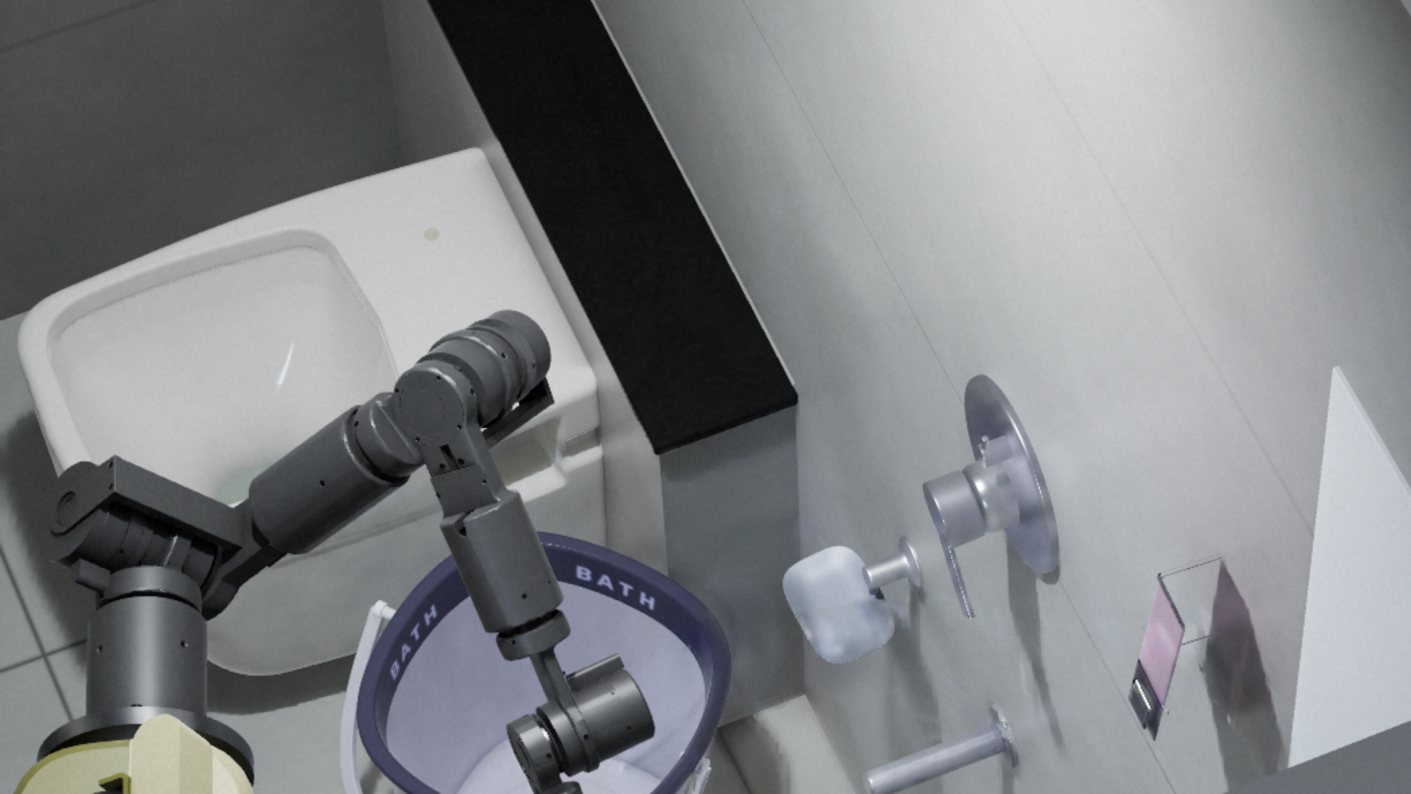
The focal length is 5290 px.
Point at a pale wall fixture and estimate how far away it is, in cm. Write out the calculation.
Location: (838, 618)
Edges: (799, 624), (919, 564)
Size in pixels = √((919 − 799)² + (624 − 564)²) = 134 px
Physical size ≈ 12.4 cm
Depth = focal length × physical size / size in pixels = 5290 × 12.4 / 134 = 489.5 cm
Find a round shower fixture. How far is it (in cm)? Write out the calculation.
Location: (990, 415)
Edges: (967, 382), (1042, 573)
Size in pixels = √((1042 − 967)² + (573 − 382)²) = 205 px
Physical size ≈ 16.7 cm
Depth = focal length × physical size / size in pixels = 5290 × 16.7 / 205 = 430.9 cm
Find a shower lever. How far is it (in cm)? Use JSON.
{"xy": [950, 505], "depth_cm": 427.4}
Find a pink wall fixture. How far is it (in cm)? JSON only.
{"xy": [1170, 639], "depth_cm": 381.9}
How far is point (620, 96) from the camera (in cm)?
515.1
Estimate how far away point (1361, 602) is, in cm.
352.4
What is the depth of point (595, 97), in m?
5.150
